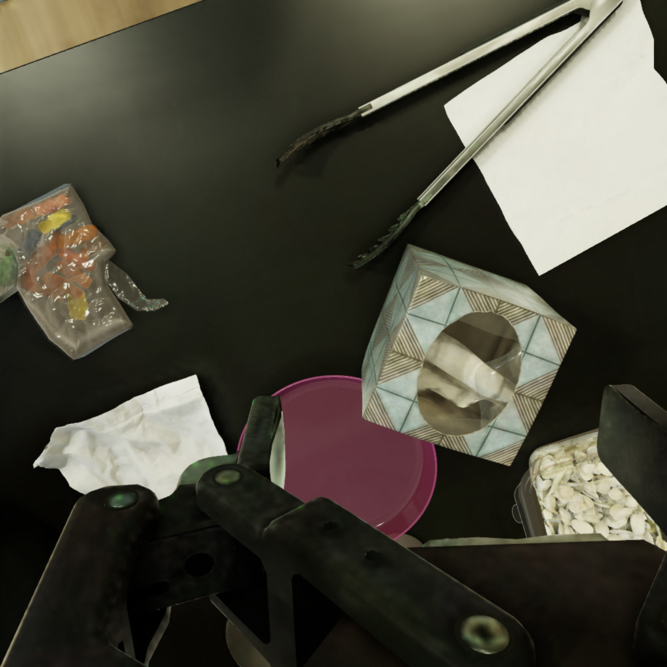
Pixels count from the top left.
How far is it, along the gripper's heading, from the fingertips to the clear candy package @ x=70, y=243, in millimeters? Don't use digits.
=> three hundred fifty-nine millimetres
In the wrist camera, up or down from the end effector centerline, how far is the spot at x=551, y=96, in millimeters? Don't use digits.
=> up one hundred two millimetres
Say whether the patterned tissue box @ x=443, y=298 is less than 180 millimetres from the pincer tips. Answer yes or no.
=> no
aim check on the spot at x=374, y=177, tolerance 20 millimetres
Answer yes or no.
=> no
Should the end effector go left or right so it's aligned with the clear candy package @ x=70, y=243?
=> left
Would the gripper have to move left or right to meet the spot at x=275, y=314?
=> left
